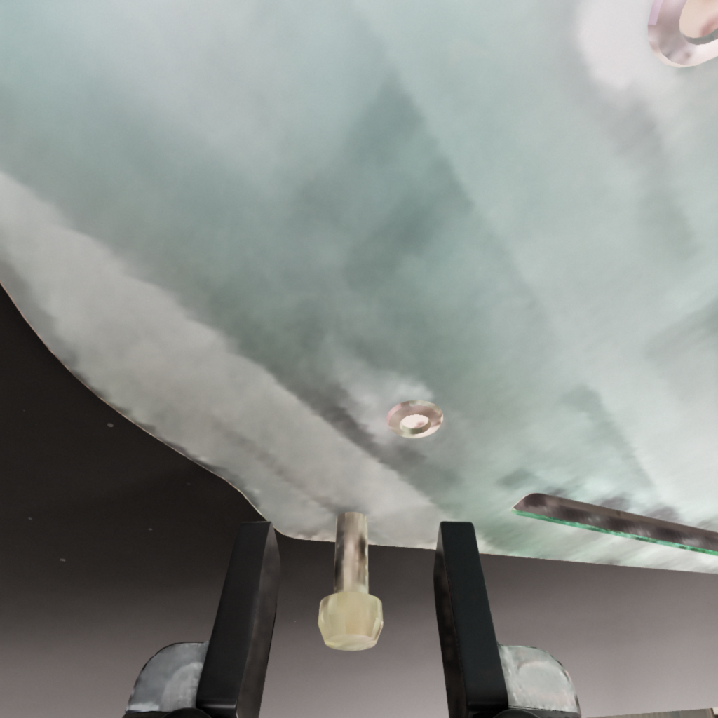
<question>What distance is pixel 565,179 from the camera at, in inches?</question>
<answer>2.5</answer>
<question>Could you estimate how far pixel 376,674 is from the camera, in inches?</question>
<answer>11.4</answer>
<question>I wonder if pixel 626,580 is further away from the camera than pixel 537,394. Reply YES or NO.</question>
<answer>YES.</answer>
